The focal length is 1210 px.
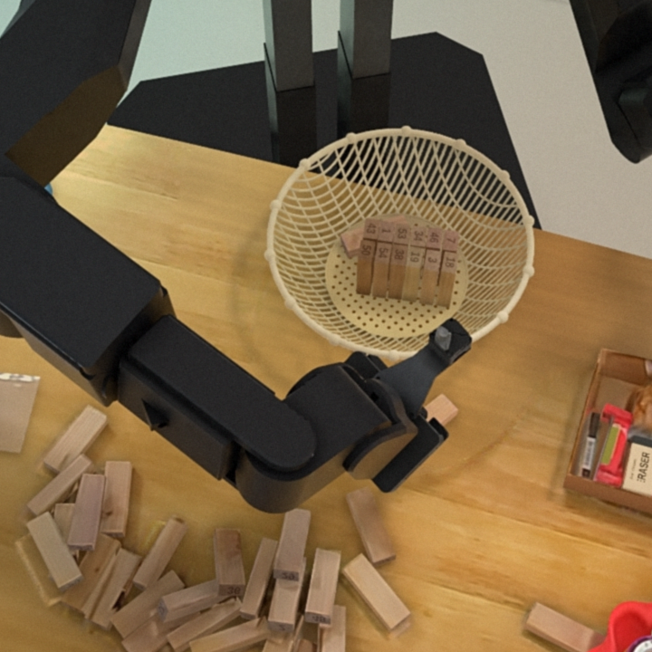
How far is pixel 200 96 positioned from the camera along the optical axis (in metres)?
1.899

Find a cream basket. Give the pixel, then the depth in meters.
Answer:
(418,314), 1.155 meters

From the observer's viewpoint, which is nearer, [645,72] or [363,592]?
[363,592]

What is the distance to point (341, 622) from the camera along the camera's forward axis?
100.5 centimetres

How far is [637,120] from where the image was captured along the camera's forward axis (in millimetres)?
1252

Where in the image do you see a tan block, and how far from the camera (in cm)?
(148,565), 102.8 cm

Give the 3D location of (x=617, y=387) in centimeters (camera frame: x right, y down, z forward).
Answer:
(27.0, 5.7, 112.5)

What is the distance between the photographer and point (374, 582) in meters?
1.028

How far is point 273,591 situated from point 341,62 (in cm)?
75.6

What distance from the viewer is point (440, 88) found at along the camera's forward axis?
6.246 feet

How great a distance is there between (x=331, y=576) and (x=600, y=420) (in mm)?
289

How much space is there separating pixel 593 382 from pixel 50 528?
1.621 feet

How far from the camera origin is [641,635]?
3.305ft

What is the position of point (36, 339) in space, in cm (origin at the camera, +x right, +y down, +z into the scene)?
(-20.4, 0.9, 85.5)

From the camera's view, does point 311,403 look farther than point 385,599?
No

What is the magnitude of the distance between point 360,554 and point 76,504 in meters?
0.249

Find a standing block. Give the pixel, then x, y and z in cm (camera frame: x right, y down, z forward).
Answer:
[363, 271], at (3.5, -5.1, 112.4)

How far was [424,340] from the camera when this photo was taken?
44.63 inches

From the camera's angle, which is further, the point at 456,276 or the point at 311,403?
the point at 456,276

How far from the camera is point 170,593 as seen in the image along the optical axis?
1024 millimetres
